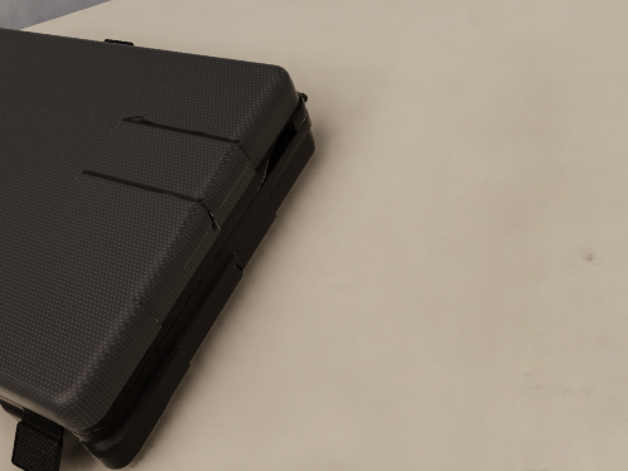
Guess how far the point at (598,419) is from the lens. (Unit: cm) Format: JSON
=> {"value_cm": 33.0}
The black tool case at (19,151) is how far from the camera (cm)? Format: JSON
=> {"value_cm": 43.5}
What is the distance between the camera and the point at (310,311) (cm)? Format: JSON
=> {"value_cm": 39.7}
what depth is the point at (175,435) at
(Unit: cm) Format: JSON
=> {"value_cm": 37.5}
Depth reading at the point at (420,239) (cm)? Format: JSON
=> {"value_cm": 40.6}
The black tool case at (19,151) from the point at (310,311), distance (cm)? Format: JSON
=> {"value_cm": 17.7}
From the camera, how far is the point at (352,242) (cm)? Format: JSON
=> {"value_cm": 41.6}
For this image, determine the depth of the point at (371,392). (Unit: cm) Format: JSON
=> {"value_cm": 36.3}
